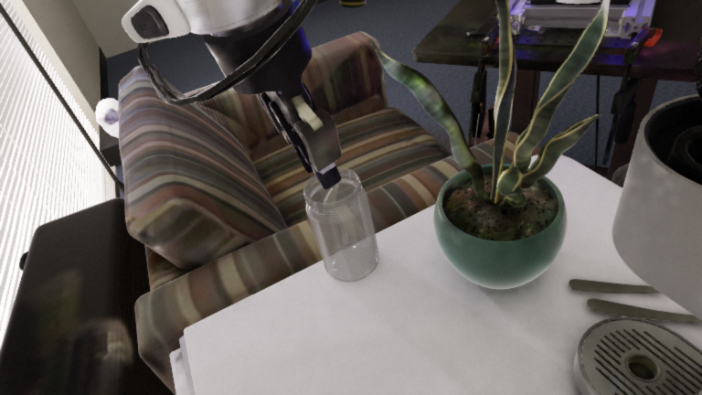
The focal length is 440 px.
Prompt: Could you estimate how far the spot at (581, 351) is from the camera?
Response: 43.2 centimetres.

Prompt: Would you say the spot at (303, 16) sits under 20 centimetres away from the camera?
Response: No.

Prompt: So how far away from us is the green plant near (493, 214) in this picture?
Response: 48.7 centimetres.

